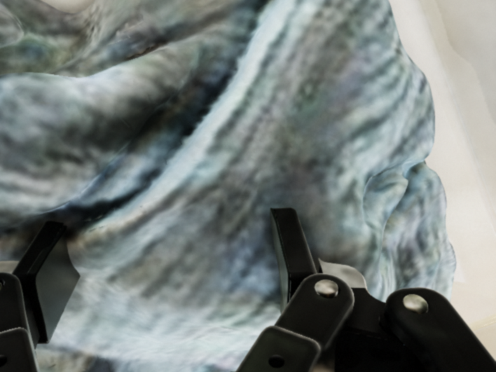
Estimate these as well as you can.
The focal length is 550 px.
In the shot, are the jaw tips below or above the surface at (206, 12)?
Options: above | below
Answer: below
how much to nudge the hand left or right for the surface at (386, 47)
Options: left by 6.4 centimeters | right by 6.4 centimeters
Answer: right by 6.4 centimeters
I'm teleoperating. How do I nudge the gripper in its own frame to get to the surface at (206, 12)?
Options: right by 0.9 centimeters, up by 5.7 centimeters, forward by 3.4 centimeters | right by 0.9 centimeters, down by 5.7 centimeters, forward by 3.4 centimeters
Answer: right by 0.9 centimeters, up by 5.7 centimeters, forward by 3.4 centimeters
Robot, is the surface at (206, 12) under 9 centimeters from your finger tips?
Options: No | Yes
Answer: Yes
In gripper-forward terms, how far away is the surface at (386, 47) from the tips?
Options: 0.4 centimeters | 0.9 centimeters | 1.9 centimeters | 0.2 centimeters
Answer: 1.9 centimeters
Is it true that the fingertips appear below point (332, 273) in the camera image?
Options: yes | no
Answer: no
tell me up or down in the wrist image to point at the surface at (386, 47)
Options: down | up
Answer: up
